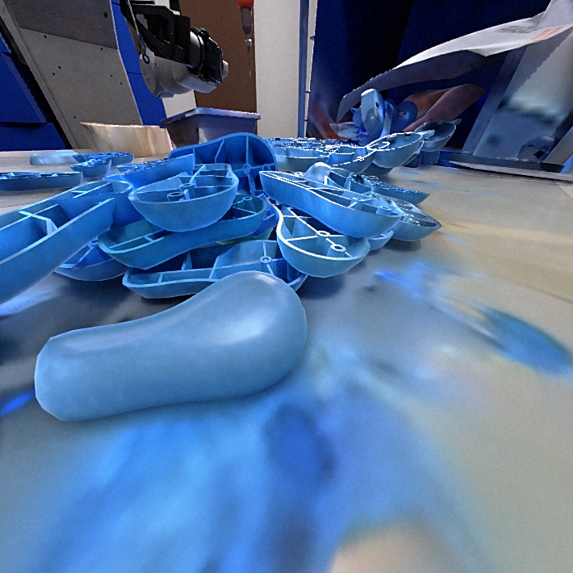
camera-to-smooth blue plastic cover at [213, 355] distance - 4.6 centimetres
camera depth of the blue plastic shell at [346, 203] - 8.9 centimetres
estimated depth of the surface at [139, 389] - 4.4 centimetres
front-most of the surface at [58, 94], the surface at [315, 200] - the surface at [315, 200]
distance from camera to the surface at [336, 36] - 60.3 centimetres
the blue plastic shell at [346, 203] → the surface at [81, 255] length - 12.7 centimetres
